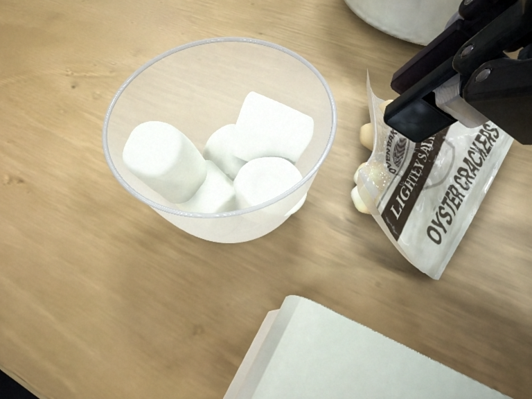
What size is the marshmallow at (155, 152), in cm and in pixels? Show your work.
True size: about 3.7 cm
Edges: (130, 133), (200, 186)
Size in the image = sqrt((200 - 130)^2 + (186 - 133)^2) = 88 px
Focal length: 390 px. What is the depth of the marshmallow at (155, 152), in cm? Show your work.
Depth = focal length * true size / size in the image = 390 * 3.7 / 88 = 16.4 cm
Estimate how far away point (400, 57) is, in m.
0.26
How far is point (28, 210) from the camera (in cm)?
21.1
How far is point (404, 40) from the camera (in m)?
0.27
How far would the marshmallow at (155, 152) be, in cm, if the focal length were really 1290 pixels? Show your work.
Depth = focal length * true size / size in the image = 1290 * 3.7 / 88 = 54.2 cm
